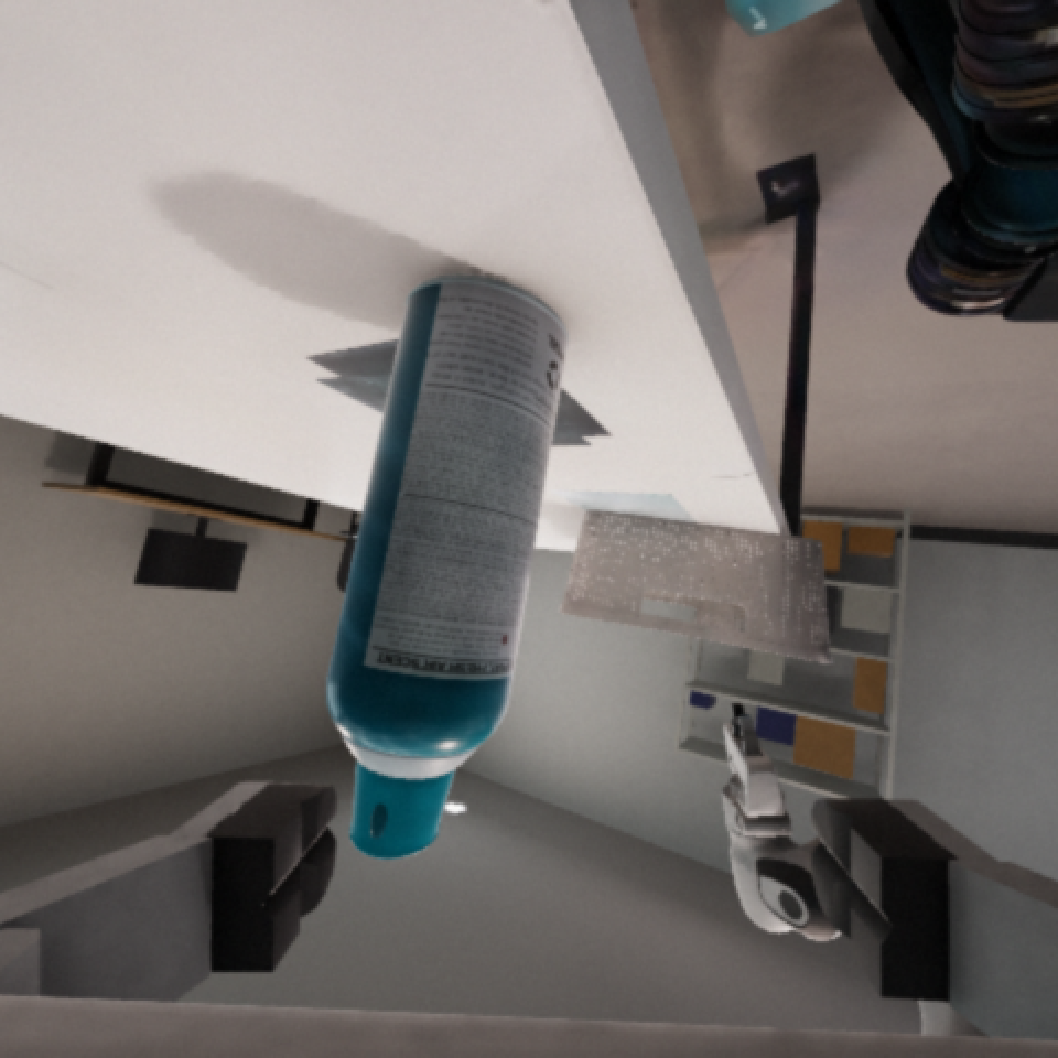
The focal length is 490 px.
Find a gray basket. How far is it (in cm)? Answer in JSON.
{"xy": [772, 560], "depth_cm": 52.9}
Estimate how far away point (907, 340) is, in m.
1.38
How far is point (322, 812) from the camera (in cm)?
7.7
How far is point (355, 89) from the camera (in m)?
0.11
